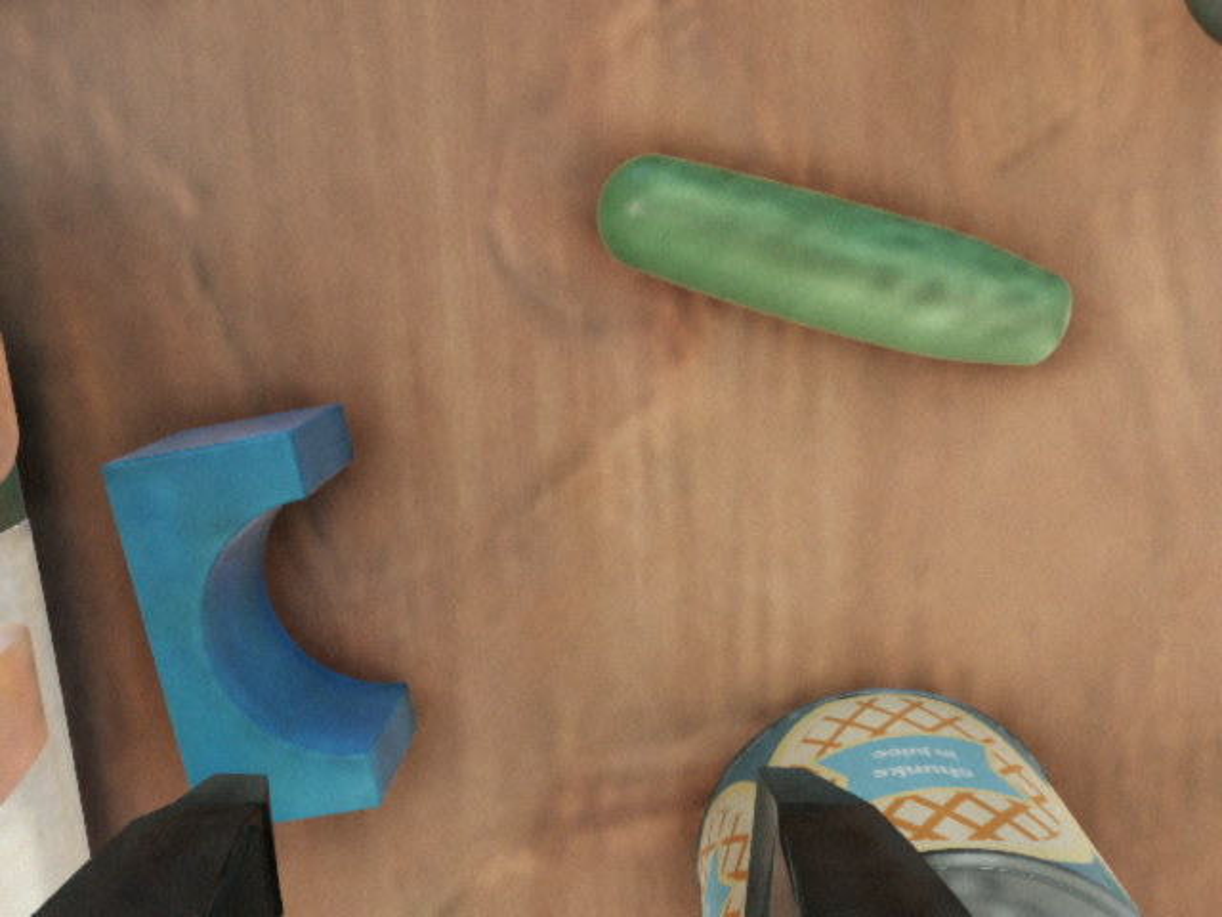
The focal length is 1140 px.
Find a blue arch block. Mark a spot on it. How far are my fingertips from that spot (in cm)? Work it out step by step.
Where the fingertips would meet: pixel (518, 858), depth ≈ 12.3 cm
Blue arch block: pixel (218, 486), depth ≈ 16.5 cm
Forward = object depth − fingertip depth = 16.5 − 12.3 = 4.2 cm
Right of the fingertips ≈ -4.7 cm
Down from the fingertips ≈ -3.9 cm
Distance = √(forward² + right² + down²) = √(4.2² + (-4.7)² + (-3.9)²) = 7.4 cm
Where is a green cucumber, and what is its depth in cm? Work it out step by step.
Position in the image: (957, 306)
Opposite edges: (599, 197), (1064, 330)
Apparent size = √((1064 − 599)² + (330 − 197)²) = 484 px
Actual size ≈ 7.1 cm
Depth = focal length × actual size / apparent size = 1140 × 7.1 / 484 = 16.7 cm
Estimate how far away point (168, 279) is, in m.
0.188
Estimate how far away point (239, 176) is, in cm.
18.4
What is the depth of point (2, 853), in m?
0.179
